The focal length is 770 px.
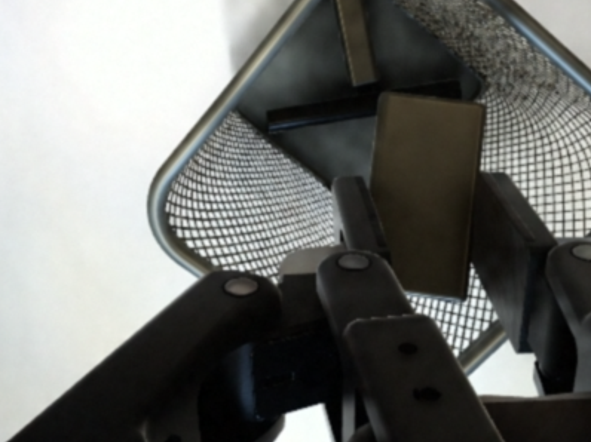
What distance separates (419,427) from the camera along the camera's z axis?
0.08 meters

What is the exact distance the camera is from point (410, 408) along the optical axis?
84 millimetres

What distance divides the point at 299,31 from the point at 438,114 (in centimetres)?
11.9

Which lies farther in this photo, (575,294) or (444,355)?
(575,294)

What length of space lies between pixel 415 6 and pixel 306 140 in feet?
0.22

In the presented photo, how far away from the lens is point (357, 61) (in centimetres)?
27.4

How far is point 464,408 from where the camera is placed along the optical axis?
0.08 m

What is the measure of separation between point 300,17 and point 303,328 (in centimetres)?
8.1

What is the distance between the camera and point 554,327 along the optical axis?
0.13 metres

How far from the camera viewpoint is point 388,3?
10.83 inches

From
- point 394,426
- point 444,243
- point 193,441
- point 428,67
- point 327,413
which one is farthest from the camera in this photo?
point 428,67

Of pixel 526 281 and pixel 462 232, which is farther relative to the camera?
pixel 462 232

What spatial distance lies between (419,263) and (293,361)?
58 millimetres

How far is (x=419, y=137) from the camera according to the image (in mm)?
171

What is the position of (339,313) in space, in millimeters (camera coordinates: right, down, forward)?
(6, 13, 109)

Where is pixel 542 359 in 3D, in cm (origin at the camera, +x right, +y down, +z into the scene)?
(4.1, 2.3, 13.1)

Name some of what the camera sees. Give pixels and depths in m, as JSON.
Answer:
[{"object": "brown rectangular block", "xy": [355, 14], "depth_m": 0.267}]

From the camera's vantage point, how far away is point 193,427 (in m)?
0.10
